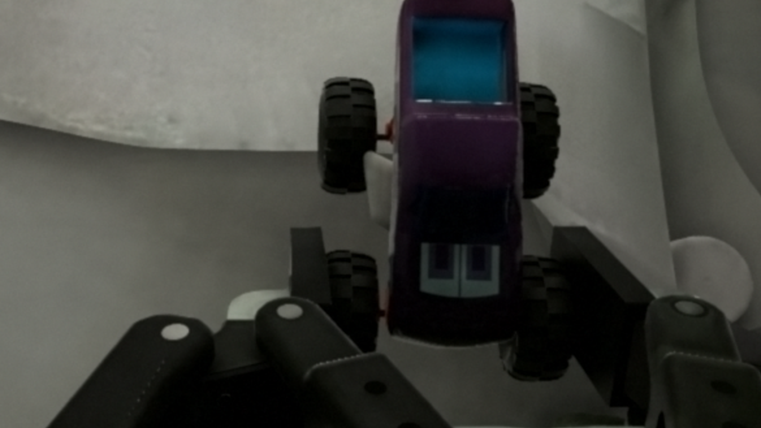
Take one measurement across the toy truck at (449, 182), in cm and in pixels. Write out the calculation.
Real size ≈ 4.9 cm
Endpoints: (330, 192), (554, 175)
Apparent size = sqrt((554 - 330)^2 + (192 - 175)^2) = 225 px
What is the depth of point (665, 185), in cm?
23.2
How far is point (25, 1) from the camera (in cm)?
23.9
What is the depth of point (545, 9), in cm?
21.5
